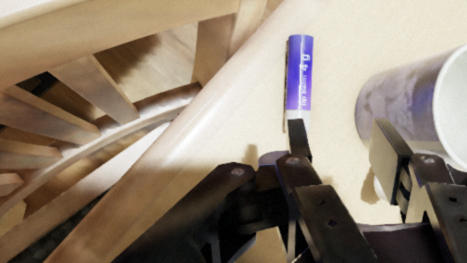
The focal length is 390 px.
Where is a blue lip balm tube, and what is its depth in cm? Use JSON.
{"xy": [300, 75], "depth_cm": 26.5}
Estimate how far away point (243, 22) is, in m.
0.248
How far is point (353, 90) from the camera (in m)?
0.298
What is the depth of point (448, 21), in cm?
32.7
